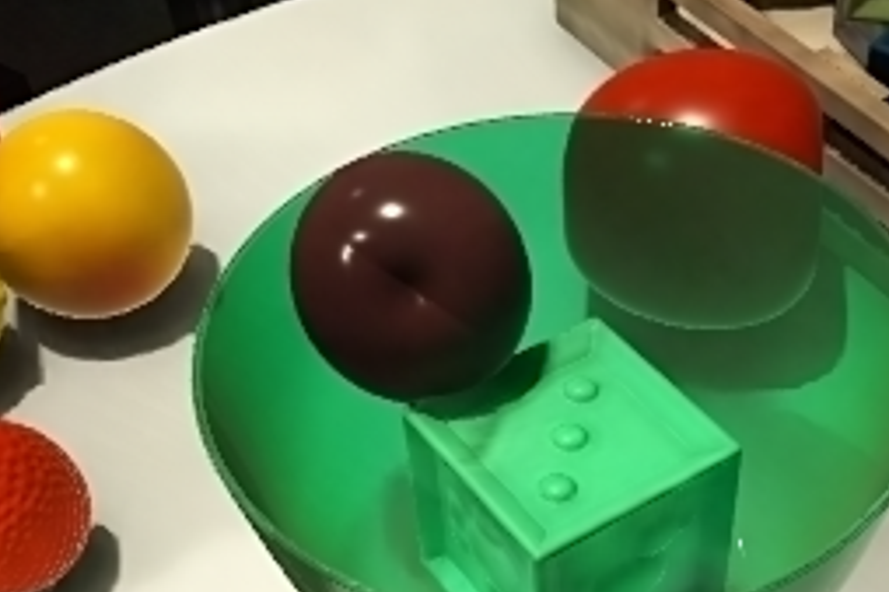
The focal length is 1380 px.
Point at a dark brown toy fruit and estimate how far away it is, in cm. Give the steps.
Location: (407, 299)
Endpoints: (411, 151), (411, 402)
Span in pixels = 402 - 151 = 251 px
Real span ≈ 5.4 cm
Distance = focal length * real span / span in pixels = 1380 * 5.4 / 251 = 29.7 cm
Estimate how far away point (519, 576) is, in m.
0.298
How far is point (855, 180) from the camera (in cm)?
40.3
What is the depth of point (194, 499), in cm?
36.4
